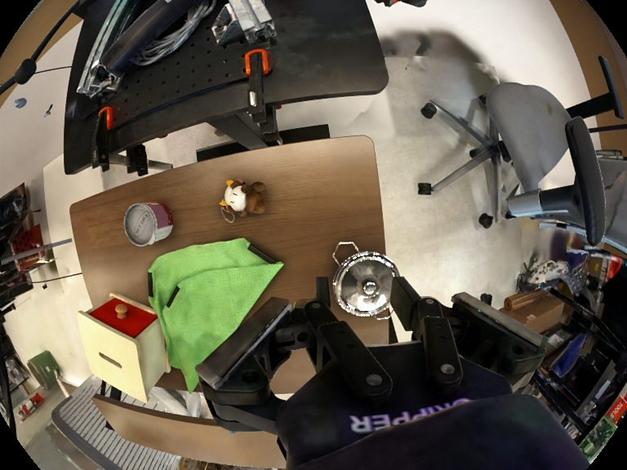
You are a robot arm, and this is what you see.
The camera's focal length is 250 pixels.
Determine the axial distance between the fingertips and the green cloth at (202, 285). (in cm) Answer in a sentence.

The forward distance from the fingertips along the gripper's axis to the green cloth at (202, 285) is 19.1 cm.

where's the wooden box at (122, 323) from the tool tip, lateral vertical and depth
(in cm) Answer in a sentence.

To bring the fingertips to the wooden box at (122, 323), the gripper must move 35.7 cm left, 14.6 cm down and 11.7 cm forward.

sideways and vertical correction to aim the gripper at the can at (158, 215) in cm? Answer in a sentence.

To line the gripper up with the can at (158, 215), it should move 26.3 cm left and 2.9 cm up.

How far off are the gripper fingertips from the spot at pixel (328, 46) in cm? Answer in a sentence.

From the end effector fingertips to the spot at pixel (328, 46) it is 32.0 cm.

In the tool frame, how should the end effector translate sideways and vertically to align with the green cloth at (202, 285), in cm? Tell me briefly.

Move 21.5 cm left and 9.5 cm down.

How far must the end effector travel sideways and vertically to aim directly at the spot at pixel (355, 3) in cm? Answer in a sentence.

For a straight-on approach to the spot at pixel (355, 3), shift the end effector 3.2 cm right and 36.1 cm up.

